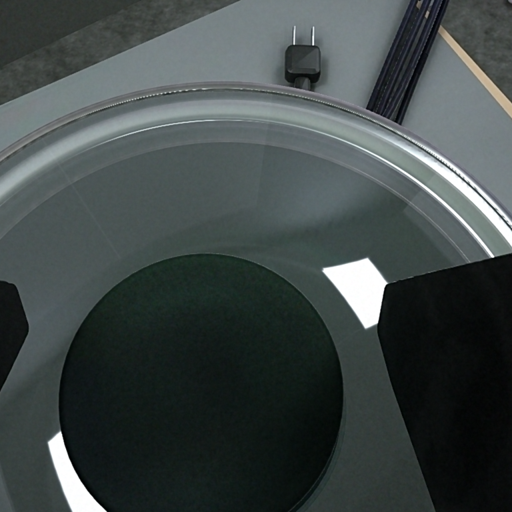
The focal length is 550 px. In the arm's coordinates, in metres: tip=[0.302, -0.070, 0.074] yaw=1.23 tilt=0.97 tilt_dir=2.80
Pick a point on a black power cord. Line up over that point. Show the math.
Black power cord: at (435, 17)
Going straight down, the gripper lands at: (203, 311)
Error right in the image ≈ 0.132 m
Error up in the image ≈ 0.245 m
Image right, in the arm's axes = (cos(yaw), sin(yaw)) = (cos(1.23), sin(1.23)) = (0.334, 0.942)
Image up, in the arm's axes = (-sin(yaw), cos(yaw)) = (-0.942, 0.334)
Move = error right × image right + error up × image up = 0.132 × (0.334, 0.942) + 0.245 × (-0.942, 0.334) = (-0.187, 0.206) m
New position = tip + move = (0.302, -0.070) + (-0.187, 0.206) = (0.115, 0.136) m
Length of the move = √((-0.187)² + 0.206²) = 0.278 m
Already lined up (within 0.02 m)? 0.278 ≥ 0.02, so no
